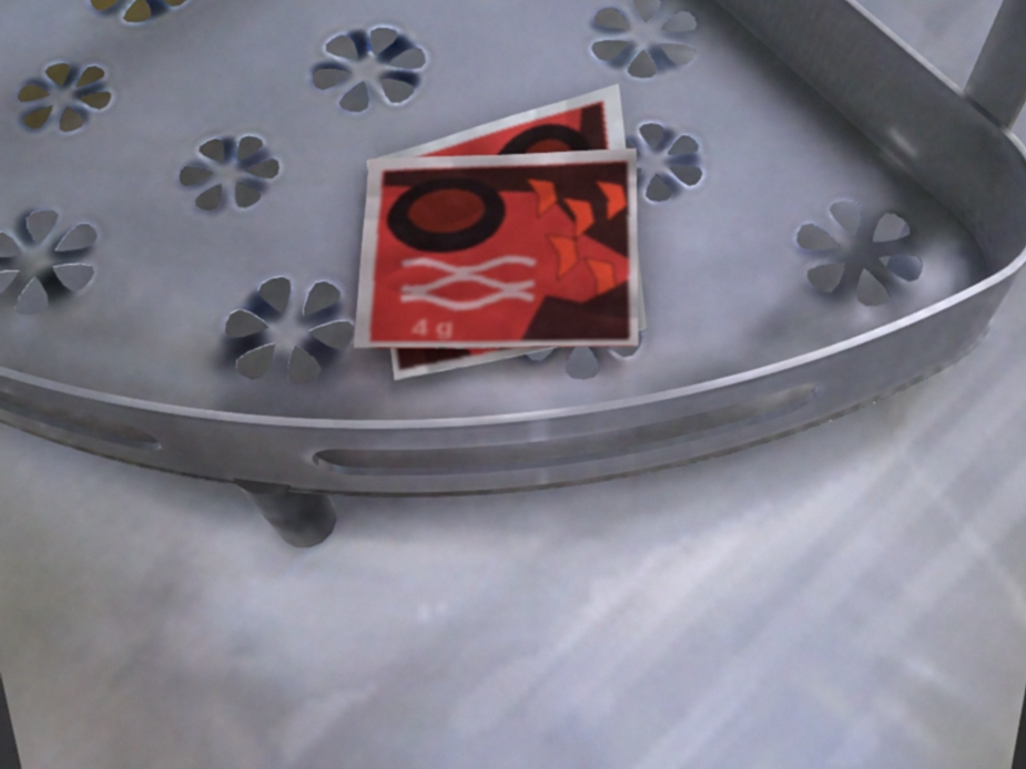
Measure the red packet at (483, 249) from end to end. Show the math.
Physical span ~ 5.9 cm
Opposite edges: (361, 251), (637, 247)
Apparent span = sqrt((637 - 361)**2 + (251 - 247)**2) = 276 px
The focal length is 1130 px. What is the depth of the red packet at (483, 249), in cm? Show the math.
Depth = focal length * physical span / apparent span = 1130 * 5.9 / 276 = 24.2 cm
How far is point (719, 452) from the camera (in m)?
0.229
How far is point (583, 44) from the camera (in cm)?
28.3
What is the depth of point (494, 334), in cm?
23.3
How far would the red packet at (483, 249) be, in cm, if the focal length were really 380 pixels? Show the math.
Depth = focal length * physical span / apparent span = 380 * 5.9 / 276 = 8.1 cm
